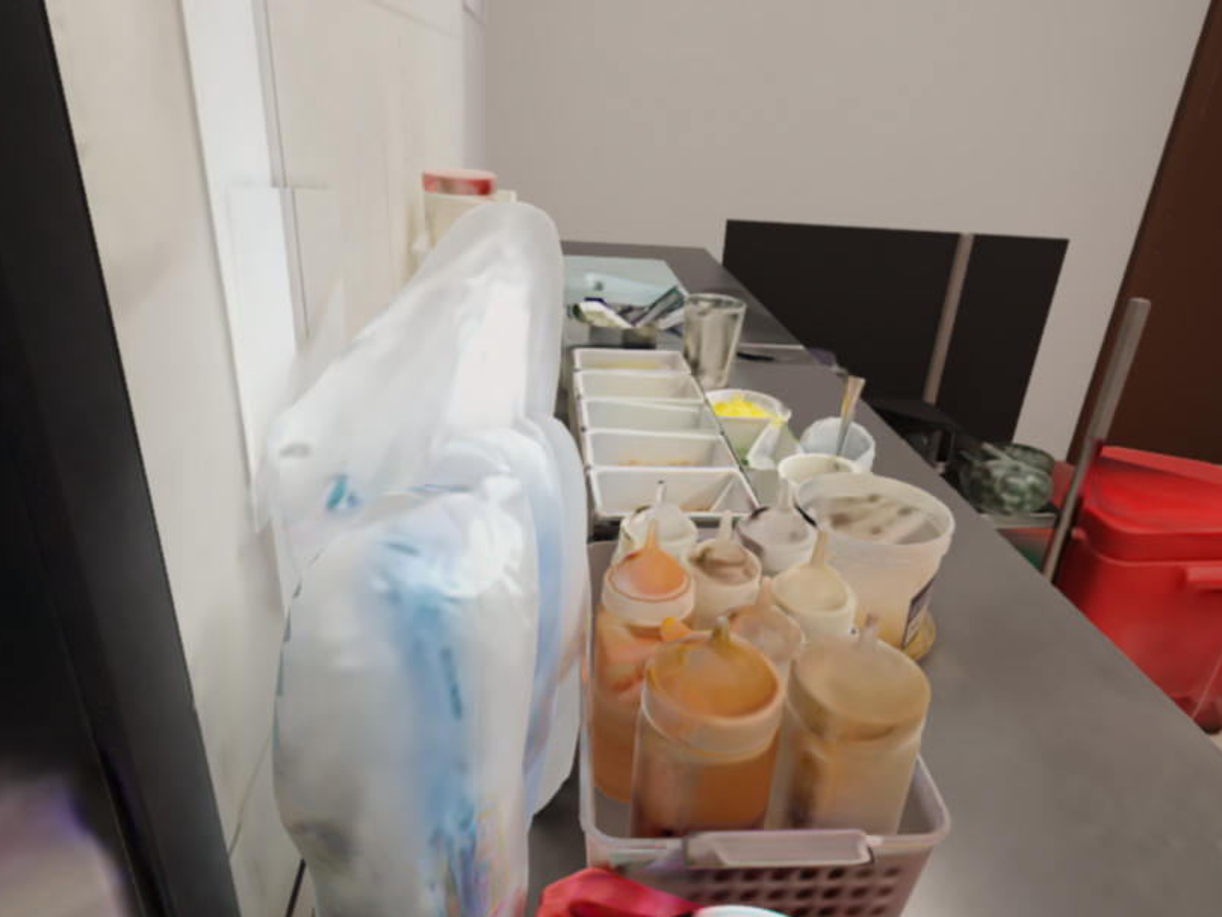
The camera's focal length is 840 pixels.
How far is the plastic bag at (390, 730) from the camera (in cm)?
28.0
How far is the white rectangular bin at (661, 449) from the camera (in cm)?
81.1
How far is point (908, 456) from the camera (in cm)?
105.2
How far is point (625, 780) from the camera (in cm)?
50.2
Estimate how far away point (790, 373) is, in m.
1.325
